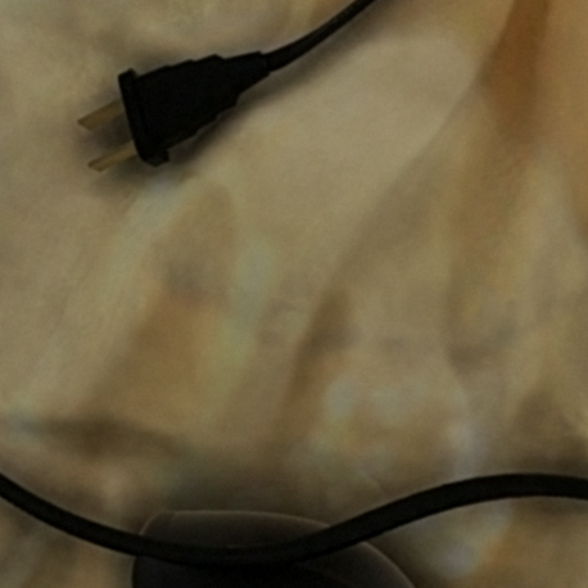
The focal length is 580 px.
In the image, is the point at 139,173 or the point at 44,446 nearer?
the point at 44,446

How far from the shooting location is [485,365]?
132 millimetres

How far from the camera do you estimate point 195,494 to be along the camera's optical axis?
14.2 cm

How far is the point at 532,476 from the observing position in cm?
10.6

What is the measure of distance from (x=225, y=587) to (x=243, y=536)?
14mm

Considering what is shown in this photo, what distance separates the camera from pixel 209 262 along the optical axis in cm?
13.3

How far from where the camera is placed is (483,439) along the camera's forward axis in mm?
133

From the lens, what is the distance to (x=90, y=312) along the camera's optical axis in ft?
0.431

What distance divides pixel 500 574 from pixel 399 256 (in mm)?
84

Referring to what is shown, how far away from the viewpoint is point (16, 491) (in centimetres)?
11.6

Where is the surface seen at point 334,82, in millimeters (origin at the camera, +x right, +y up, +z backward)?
(9, 52, -139)

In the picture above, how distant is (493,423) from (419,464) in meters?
0.021

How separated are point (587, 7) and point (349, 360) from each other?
121 millimetres

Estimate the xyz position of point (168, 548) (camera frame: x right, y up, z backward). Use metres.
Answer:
(-0.026, -0.050, -0.107)

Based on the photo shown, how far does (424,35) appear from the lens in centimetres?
13.8

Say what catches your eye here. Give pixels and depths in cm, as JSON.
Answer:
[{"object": "black power cord", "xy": [200, 84], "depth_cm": 13.6}]

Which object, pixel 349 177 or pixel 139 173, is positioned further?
pixel 139 173
